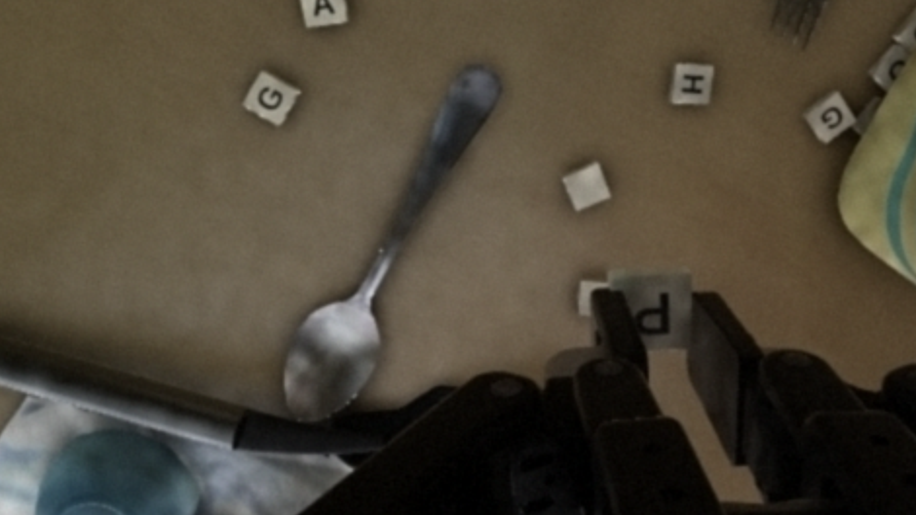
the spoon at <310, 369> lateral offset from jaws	Left: 134 millimeters.
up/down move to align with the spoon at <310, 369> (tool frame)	Down: 99 millimeters.
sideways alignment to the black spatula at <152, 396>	Left: 200 millimeters.
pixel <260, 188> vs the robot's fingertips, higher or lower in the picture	Higher.
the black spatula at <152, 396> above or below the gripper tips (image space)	Below.
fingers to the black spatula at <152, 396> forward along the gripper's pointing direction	144 millimeters.
